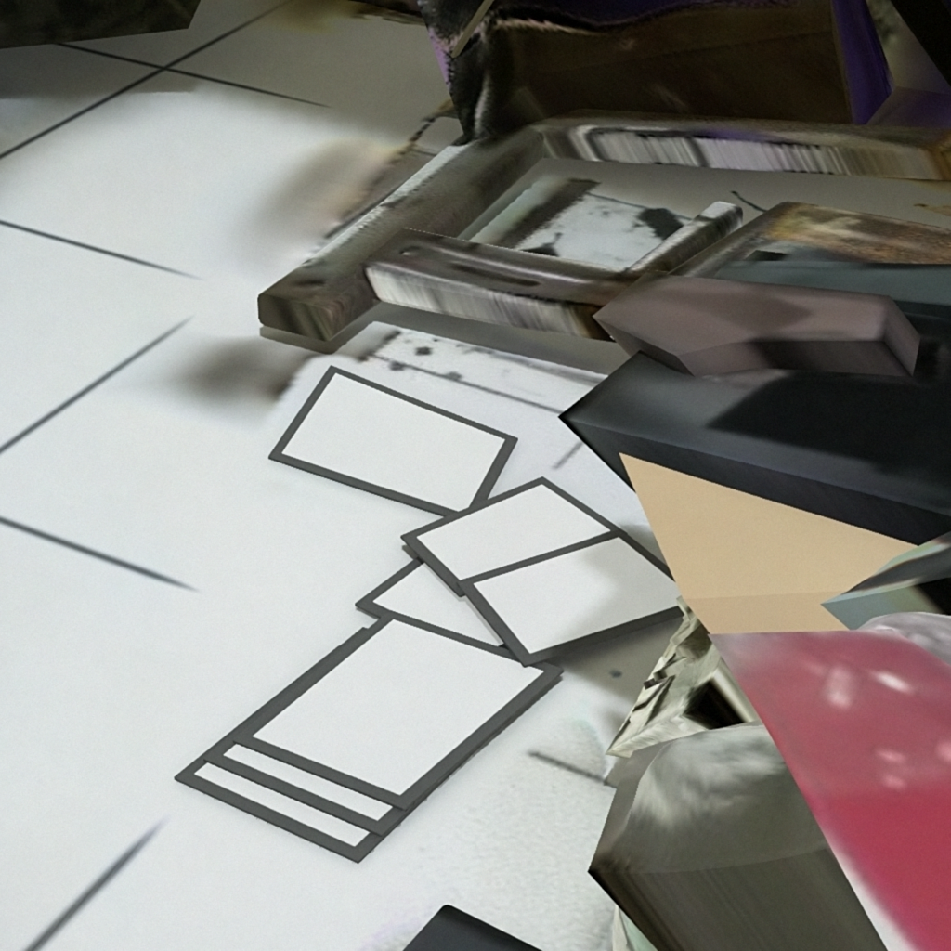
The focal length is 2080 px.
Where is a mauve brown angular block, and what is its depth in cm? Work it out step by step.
Pixel: (804, 318)
Edge pixels: (594, 317), (918, 346)
Apparent size = sqrt((918 - 594)**2 + (346 - 317)**2) = 325 px
Real size ~ 15.2 cm
Depth = focal length * real size / apparent size = 2080 * 15.2 / 325 = 97.3 cm
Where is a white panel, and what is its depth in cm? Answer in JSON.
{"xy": [362, 733], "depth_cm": 105.6}
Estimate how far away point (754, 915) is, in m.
0.715
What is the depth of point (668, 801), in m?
0.748
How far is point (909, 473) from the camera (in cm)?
85.3
